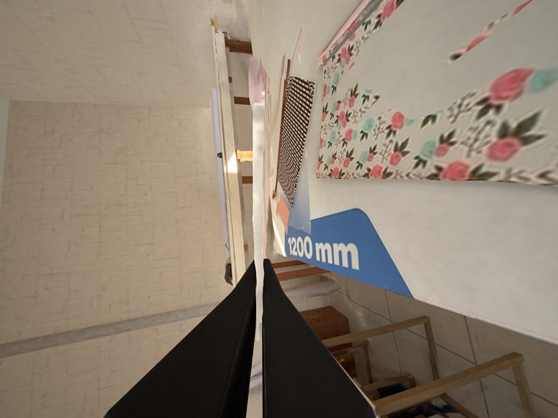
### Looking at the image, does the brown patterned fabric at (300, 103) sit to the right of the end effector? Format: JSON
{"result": true}

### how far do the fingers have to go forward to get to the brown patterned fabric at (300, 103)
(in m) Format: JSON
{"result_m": 0.222}

